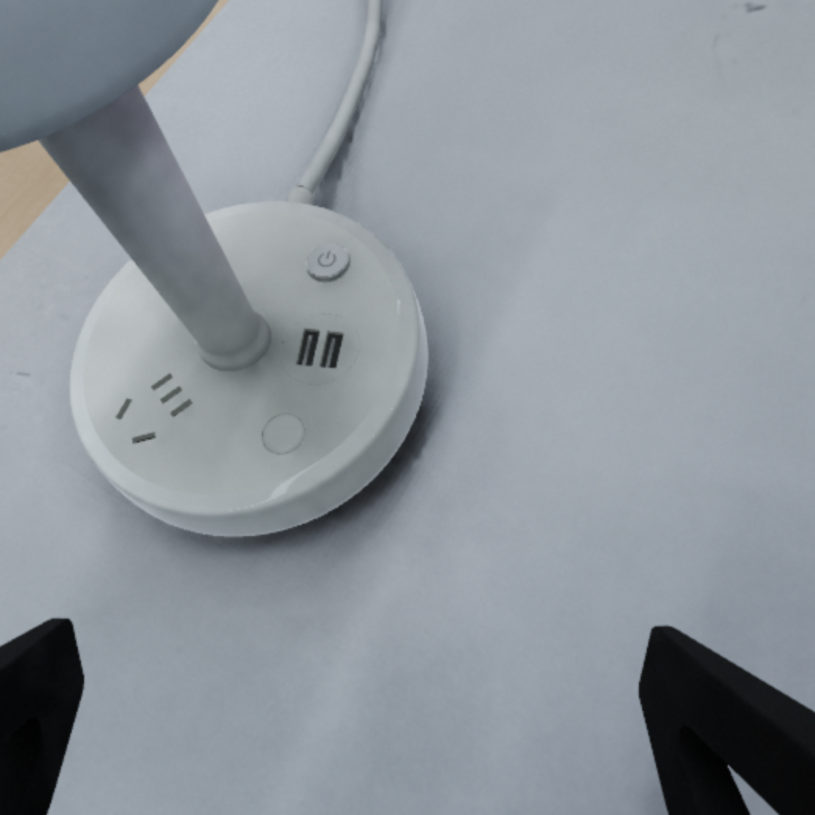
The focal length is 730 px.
Prompt: lateral/vertical alignment correction for the white lamp power cord
Reply in plain English.
Response: Shift it 0.6 cm to the left and 8.1 cm up.

Prompt: Vertical offset of the spot at pixel (217, 245) w.r.t. gripper axis, tool frame. Reply in plain English.
Response: That's 4.2 cm up, gripper frame.

Prompt: how far is the spot at pixel (217, 245) off the gripper centerline, left or right? Reply in plain English.
Response: It's 4.0 cm to the left.

Prompt: What advance is still needed to bring the fingertips level with the white lamp power cord? Reply in plain English.
Response: Roughly 25.4 cm.

Prompt: How far forward of the tool tip is the spot at pixel (217, 245), along the tool axis? Reply in plain English.
Response: 10.6 cm.

